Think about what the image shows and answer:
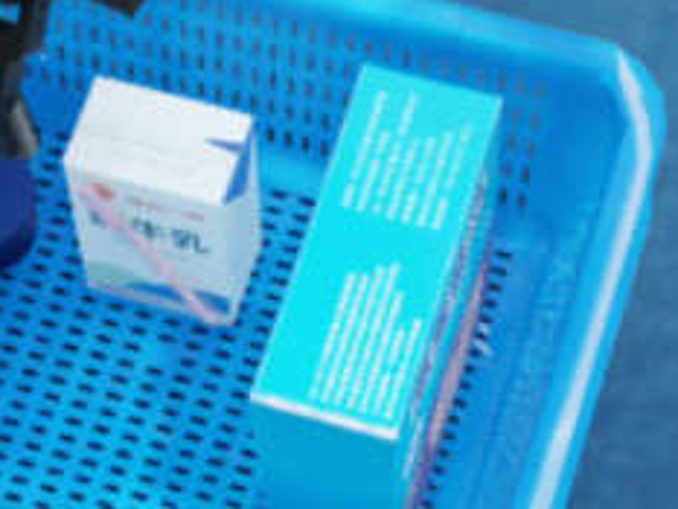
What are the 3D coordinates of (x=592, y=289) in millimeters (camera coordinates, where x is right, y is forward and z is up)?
(92, 1014, -13)

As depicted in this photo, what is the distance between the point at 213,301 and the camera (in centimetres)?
110.0

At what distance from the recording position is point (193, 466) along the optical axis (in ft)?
3.588

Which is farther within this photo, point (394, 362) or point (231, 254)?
point (231, 254)

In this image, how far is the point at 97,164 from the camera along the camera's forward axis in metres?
1.034

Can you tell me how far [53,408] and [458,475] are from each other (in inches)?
6.45

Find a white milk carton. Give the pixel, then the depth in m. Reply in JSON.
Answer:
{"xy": [161, 248], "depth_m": 1.069}

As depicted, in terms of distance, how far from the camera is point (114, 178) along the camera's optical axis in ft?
3.388

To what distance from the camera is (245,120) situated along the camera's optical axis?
3.421 ft

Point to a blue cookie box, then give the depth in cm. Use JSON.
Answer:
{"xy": [408, 271], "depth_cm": 95.2}

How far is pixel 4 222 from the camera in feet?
3.621

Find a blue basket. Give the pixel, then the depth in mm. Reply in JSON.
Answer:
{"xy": [571, 330], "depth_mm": 1007}

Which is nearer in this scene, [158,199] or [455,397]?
[158,199]

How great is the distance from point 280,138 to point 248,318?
0.077 metres

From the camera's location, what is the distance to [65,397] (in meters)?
1.108

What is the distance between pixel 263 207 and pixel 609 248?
17.9cm

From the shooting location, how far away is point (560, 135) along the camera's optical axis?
1.086m

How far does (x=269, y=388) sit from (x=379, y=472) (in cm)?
5.4

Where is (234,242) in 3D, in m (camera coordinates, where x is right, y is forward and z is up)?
(-0.041, 1.072, 0.005)

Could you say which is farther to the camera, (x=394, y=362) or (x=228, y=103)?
(x=228, y=103)
